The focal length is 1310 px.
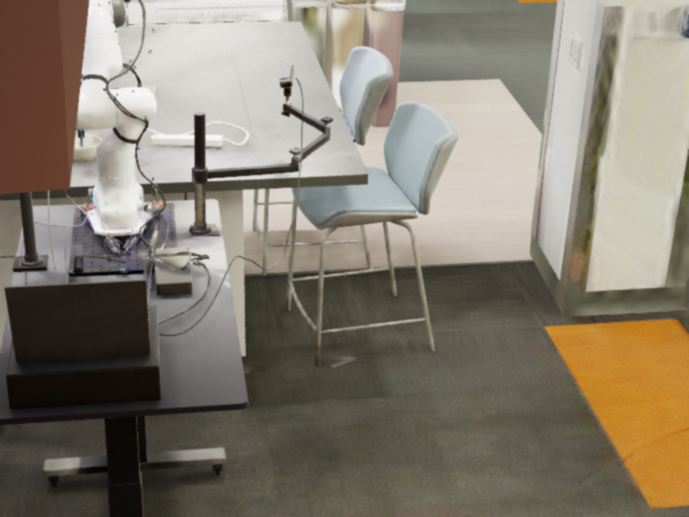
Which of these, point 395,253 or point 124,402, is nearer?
point 124,402

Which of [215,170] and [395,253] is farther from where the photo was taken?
[395,253]

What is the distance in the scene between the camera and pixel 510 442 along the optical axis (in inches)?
185.36

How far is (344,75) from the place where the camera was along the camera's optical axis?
19.514ft

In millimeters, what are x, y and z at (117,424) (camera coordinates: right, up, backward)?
(-556, -408, -3206)

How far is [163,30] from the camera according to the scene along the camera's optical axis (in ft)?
19.133

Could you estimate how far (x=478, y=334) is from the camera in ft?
17.730

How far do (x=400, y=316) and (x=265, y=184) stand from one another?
1.361 m

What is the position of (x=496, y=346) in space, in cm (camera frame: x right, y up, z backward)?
(61.9, -35.6, -532.2)

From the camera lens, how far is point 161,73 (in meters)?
5.303

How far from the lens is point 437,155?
4910mm

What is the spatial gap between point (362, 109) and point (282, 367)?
1.189 meters

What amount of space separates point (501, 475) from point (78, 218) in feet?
5.590

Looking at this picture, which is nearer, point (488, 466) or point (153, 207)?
point (153, 207)

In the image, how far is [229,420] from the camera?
15.767 ft

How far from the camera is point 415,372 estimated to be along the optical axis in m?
5.125

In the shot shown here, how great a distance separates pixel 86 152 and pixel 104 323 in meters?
1.534
